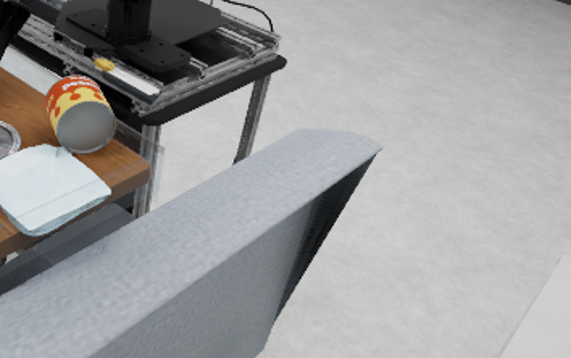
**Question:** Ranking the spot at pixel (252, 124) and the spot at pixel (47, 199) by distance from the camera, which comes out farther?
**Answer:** The spot at pixel (252, 124)

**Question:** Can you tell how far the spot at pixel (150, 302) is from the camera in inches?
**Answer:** 12.9 inches

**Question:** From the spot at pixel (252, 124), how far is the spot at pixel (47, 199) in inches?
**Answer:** 24.0 inches

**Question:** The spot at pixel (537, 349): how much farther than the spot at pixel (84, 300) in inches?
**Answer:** 7.5 inches

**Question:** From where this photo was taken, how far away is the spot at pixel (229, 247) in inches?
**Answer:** 15.1 inches

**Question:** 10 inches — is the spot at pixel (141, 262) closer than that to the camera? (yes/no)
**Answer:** No

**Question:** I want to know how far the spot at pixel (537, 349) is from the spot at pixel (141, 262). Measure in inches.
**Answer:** 13.1 inches

